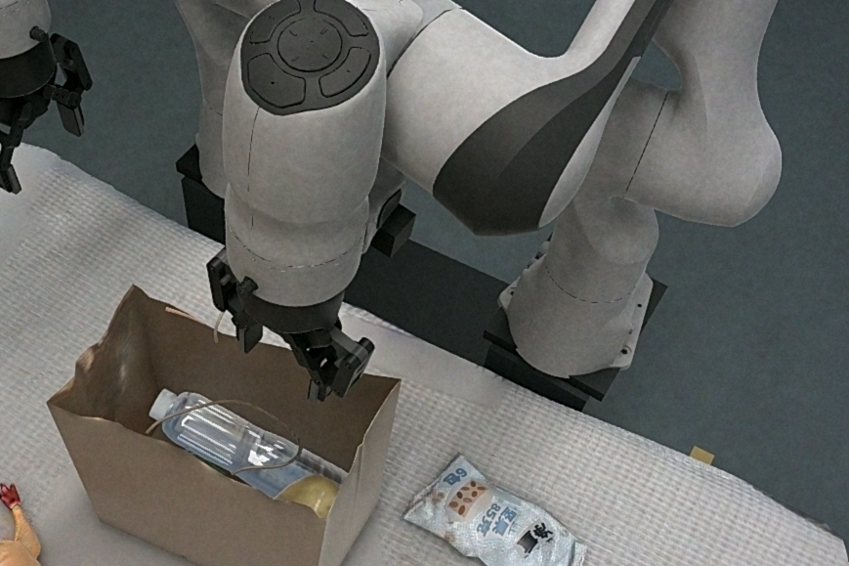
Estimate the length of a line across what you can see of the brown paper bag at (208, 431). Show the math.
True size ≈ 34.1 cm
Edges: (75, 370), (374, 507)
Size in the image = √((374 − 75)² + (507 − 370)²) = 329 px
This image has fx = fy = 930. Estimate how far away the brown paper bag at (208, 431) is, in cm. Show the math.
Depth = focal length × true size ÷ size in the image = 930 × 34.1 ÷ 329 = 96.4 cm
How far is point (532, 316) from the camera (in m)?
1.141
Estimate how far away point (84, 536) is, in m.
1.045
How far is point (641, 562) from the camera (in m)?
1.059
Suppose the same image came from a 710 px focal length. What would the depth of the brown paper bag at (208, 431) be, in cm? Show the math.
Depth = focal length × true size ÷ size in the image = 710 × 34.1 ÷ 329 = 73.6 cm
